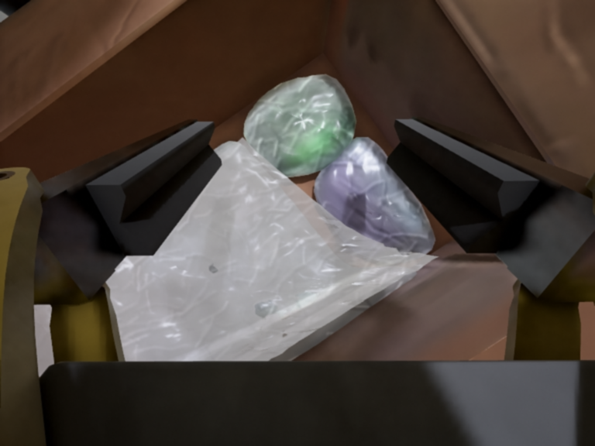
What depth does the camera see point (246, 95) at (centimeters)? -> 17.7
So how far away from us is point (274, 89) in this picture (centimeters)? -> 17.0
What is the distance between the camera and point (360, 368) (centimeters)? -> 1.9
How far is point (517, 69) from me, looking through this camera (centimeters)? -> 8.9
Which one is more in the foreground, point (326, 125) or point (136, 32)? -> point (136, 32)
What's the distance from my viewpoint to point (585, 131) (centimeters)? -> 8.7
